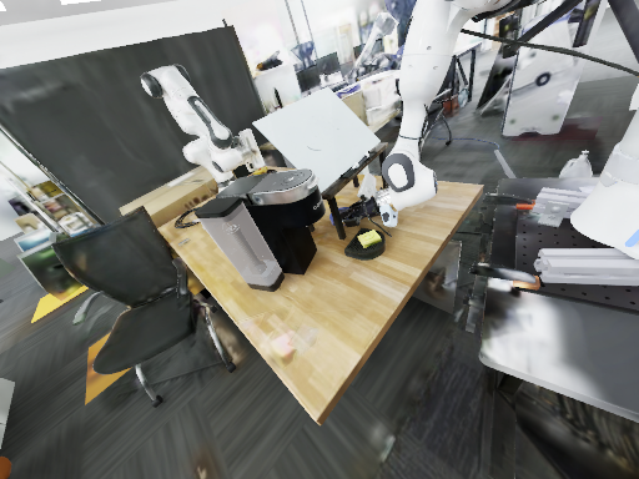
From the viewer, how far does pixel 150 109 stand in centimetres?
177.6

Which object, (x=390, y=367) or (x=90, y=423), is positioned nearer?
(x=390, y=367)

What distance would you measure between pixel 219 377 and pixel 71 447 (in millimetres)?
893

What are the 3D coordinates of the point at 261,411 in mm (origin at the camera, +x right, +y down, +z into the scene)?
(-295, 872, 1136)

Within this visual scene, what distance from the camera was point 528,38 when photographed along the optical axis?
60.2cm

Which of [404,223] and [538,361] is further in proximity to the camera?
[404,223]

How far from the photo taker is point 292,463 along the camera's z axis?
94.8 centimetres

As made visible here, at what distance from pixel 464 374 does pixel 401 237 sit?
0.777 metres

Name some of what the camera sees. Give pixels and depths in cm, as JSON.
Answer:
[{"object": "coffee machine drip tray", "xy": [355, 248], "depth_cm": 71.2}, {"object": "water tank", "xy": [248, 243], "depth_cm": 59.9}, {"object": "small table stand", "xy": [337, 183], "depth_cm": 72.4}, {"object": "whiteboard", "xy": [326, 144], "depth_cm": 76.8}, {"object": "chair", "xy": [156, 313], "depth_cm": 121.7}]

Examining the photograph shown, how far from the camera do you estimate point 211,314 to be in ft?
5.784

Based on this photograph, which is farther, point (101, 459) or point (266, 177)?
point (101, 459)

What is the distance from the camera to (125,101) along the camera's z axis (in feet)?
5.514

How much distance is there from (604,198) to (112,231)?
172.5 cm

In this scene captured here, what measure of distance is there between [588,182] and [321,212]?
70.3 cm

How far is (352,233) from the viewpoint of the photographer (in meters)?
0.823

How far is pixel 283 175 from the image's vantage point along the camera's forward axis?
60.0cm

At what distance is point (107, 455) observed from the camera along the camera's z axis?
1186 millimetres

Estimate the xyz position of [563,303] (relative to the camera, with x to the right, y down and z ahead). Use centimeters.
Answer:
(42.4, 11.2, 38.8)
